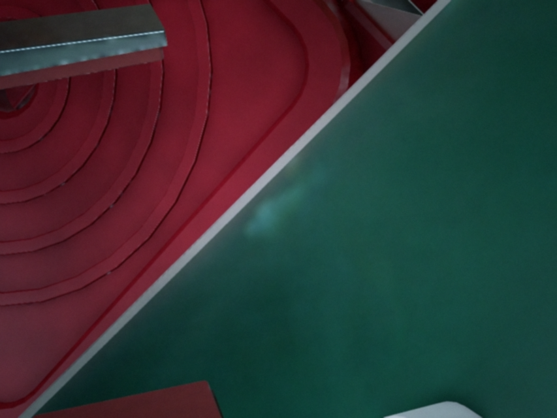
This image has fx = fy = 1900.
### between pixel <302, 88> and pixel <111, 401> which is further from camera
A. pixel <302, 88>
B. pixel <111, 401>
A.

### Work out how far pixel <190, 153> is from pixel <212, 91>.
A. 0.03 metres
B. 0.02 metres
A.

### What's the z-distance of pixel <190, 153> from the camera?
A. 0.51 metres
B. 0.90 metres
C. 1.60 metres
D. 2.85 metres
B.

### I want to know how far pixel <213, 208> is from the camera.
A. 0.89 metres
B. 0.47 metres
A.

### distance from camera to pixel <212, 91>?
A. 0.37 metres
B. 1.40 metres
C. 0.58 metres
D. 0.90 metres
D.

